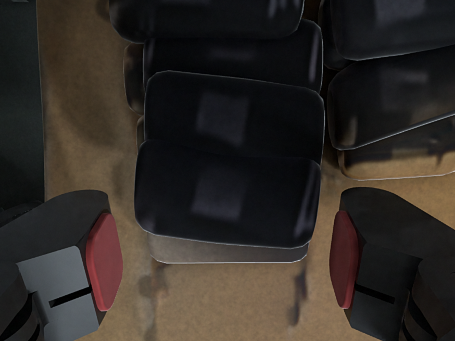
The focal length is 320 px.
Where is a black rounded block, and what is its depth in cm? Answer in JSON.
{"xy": [192, 184], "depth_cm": 12.5}
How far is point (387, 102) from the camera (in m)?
0.144
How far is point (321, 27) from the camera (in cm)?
15.4
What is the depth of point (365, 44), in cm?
13.1
